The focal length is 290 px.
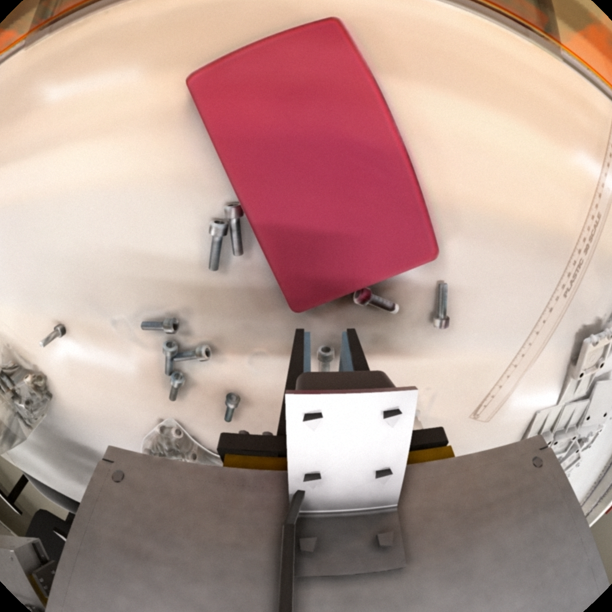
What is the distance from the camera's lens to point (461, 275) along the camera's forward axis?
0.150 m

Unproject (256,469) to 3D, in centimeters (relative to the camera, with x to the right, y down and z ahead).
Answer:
(-1.5, 4.9, 7.5)

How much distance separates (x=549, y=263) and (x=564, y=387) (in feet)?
0.452

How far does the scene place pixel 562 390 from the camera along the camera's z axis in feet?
0.616

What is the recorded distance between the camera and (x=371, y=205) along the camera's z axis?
0.407 ft

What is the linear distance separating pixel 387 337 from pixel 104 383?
214 millimetres

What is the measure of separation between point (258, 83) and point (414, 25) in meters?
0.096

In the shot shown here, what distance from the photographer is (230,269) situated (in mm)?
149

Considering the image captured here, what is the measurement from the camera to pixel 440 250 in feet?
0.473

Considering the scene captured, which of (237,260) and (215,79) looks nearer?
(215,79)

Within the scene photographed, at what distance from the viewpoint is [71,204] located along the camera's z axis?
131 mm

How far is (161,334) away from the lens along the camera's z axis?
0.165 metres

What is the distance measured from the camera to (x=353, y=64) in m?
0.097

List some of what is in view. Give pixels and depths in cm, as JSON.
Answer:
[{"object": "clear ruler", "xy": [516, 376], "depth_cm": 17.7}, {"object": "silver screw", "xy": [200, 353], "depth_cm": 15.8}, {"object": "light grey bracket", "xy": [577, 375], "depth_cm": 16.6}, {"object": "pink box", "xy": [364, 201], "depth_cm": 12.3}]

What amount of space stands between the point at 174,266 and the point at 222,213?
4.1 centimetres

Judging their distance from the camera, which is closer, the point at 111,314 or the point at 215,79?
the point at 215,79

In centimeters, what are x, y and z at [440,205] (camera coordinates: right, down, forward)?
(7.2, -5.3, 13.5)

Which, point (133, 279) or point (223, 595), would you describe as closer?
point (223, 595)
